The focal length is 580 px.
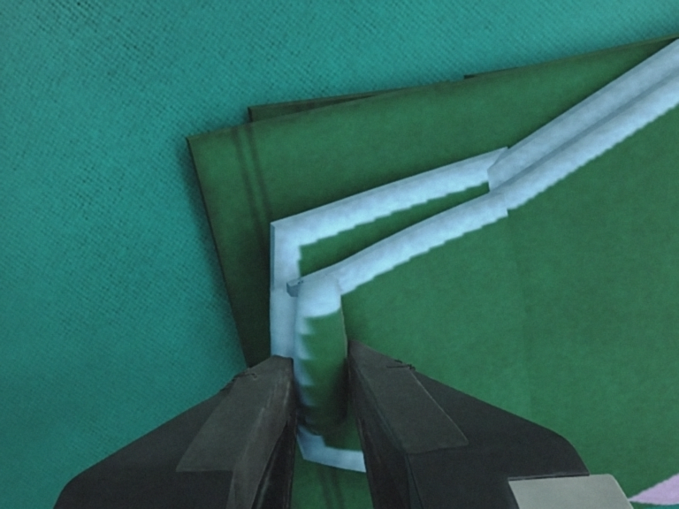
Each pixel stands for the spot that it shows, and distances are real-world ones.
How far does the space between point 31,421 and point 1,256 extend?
58 mm

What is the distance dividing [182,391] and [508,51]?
0.152m

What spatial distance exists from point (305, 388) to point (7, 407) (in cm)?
12.0

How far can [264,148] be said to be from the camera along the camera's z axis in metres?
0.172

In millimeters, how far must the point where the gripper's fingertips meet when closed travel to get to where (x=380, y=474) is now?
43

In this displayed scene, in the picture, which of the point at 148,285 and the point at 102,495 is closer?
the point at 102,495

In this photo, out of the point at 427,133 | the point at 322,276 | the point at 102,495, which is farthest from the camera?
the point at 427,133

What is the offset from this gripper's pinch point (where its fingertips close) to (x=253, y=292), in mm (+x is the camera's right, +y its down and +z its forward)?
(-22, -16, 22)

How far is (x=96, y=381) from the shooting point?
0.195 meters

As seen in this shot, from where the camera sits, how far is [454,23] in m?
0.175

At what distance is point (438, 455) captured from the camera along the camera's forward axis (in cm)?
8.4

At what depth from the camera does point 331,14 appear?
172mm

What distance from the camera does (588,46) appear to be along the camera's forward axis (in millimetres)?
178

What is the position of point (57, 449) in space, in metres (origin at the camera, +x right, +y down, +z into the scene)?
(-0.097, 0.067, 0.200)

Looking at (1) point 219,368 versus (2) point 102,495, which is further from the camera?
(1) point 219,368

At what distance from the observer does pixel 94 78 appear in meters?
0.173

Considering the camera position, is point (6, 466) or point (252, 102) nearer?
point (252, 102)

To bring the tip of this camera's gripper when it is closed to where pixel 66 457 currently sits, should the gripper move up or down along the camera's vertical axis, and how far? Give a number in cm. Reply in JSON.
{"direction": "down", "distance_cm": 4.3}

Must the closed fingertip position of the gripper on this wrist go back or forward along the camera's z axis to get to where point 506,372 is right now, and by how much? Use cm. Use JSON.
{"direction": "forward", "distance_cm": 2.2}

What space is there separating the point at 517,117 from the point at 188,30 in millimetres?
101

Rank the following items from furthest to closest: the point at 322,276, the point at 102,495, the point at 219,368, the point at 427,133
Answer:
the point at 219,368 > the point at 427,133 > the point at 322,276 > the point at 102,495

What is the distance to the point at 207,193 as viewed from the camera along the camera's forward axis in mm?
174

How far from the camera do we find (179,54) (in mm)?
173

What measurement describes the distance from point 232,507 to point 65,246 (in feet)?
0.430

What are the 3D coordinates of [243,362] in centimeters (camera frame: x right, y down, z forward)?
(-3.2, 3.7, 19.6)

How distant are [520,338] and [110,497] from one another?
0.134 metres

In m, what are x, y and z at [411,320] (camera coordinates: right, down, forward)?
(0.021, 0.019, 0.167)
